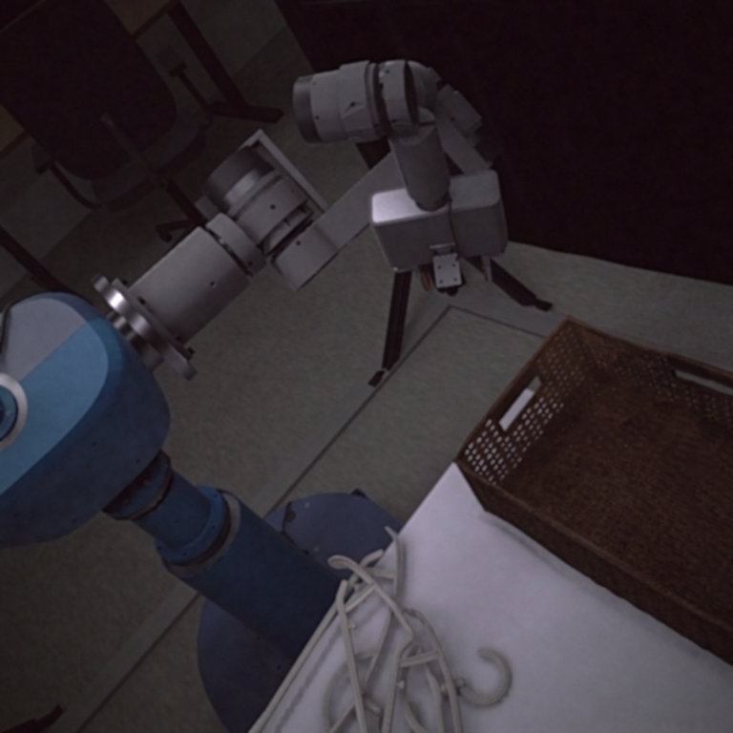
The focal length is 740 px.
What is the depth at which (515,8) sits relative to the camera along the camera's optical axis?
1581mm

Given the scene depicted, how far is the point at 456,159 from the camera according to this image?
90.8cm

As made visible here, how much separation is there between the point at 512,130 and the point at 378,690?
1.407 meters

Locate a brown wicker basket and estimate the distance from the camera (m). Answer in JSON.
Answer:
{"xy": [656, 537], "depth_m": 0.871}

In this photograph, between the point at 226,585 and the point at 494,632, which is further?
the point at 226,585

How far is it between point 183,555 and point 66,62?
1.819 meters

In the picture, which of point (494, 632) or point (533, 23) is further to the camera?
point (533, 23)

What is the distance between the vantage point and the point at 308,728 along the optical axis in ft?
3.059

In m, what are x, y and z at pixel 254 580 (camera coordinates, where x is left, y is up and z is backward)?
(0.188, -0.360, -1.246)

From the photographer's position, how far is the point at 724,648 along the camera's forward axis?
0.729 meters

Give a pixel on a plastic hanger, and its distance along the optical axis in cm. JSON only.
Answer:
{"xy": [447, 670], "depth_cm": 86.5}

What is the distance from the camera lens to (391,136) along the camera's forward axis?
2.253ft

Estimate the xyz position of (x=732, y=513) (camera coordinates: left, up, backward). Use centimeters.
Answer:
(-42.0, -16.9, -85.1)

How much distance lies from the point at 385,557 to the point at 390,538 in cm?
48.8

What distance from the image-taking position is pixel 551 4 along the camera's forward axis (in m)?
1.492

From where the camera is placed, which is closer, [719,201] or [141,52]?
[719,201]

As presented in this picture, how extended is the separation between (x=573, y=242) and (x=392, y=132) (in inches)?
60.29

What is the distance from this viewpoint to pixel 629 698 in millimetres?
791

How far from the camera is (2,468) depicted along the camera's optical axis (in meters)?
0.763
